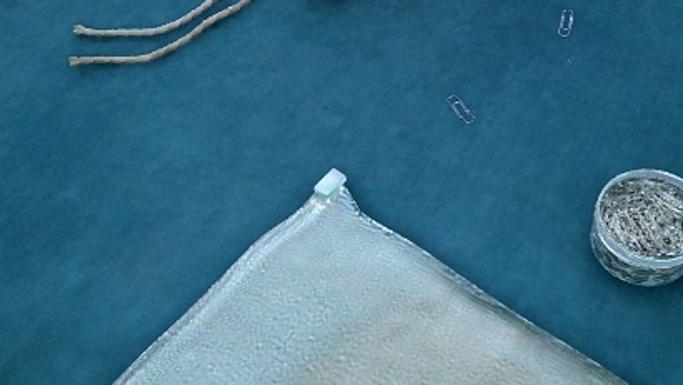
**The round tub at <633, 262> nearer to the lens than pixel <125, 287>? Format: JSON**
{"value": true}

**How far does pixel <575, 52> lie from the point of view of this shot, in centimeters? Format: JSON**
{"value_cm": 47.0}

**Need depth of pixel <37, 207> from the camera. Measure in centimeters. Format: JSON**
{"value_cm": 49.0}

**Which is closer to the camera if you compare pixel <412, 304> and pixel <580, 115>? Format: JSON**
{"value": "pixel <412, 304>"}

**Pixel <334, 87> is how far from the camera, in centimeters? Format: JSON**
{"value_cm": 49.7}

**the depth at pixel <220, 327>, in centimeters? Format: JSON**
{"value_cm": 37.2}

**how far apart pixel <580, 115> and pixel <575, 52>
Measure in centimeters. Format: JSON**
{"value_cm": 5.8}

